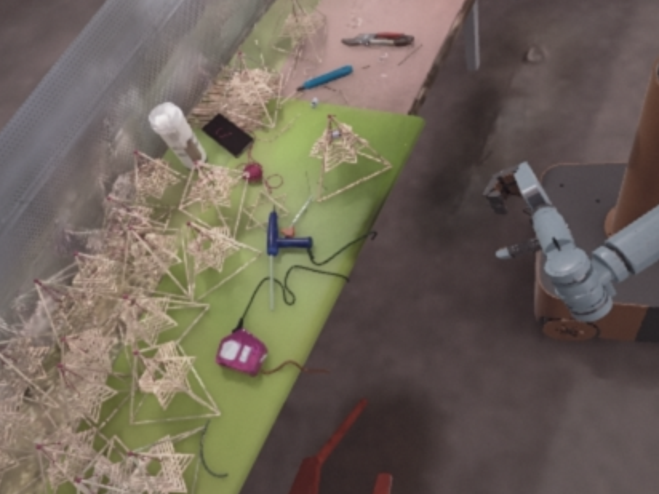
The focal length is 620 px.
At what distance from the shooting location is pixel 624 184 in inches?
63.44

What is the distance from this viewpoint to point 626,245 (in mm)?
970

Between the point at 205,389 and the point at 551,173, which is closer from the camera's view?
the point at 205,389

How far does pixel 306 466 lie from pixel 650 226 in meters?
0.862

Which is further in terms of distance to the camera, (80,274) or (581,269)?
(80,274)

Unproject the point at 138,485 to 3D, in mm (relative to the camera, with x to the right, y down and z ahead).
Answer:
(-362, 449, 1147)

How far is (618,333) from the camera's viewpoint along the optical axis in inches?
71.59

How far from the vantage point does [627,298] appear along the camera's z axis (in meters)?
1.683

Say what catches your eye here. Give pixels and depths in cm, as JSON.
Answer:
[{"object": "black phone", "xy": [239, 144], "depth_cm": 162.1}]

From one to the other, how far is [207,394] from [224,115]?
802 millimetres

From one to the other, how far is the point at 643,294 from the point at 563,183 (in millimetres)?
407

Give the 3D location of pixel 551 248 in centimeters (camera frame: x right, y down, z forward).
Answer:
(34.7, 0.3, 101.6)

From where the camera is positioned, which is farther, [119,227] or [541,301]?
[541,301]

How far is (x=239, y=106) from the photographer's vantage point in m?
1.712

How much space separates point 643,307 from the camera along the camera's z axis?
65.72 inches

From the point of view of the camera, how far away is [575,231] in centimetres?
181.8

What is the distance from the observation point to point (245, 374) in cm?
126.9

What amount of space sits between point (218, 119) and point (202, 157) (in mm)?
137
